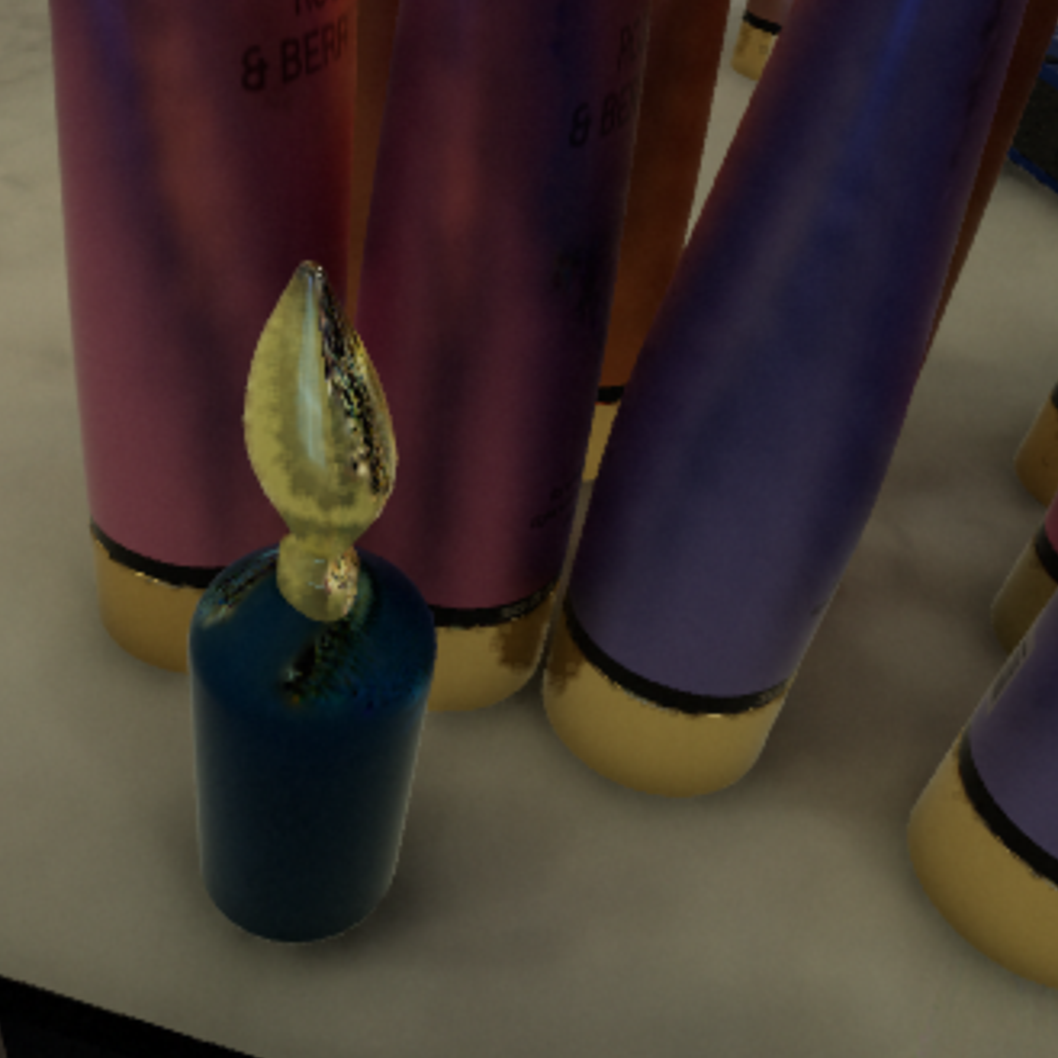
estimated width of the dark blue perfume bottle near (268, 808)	3.3 cm
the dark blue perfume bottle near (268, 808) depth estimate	16.1 cm
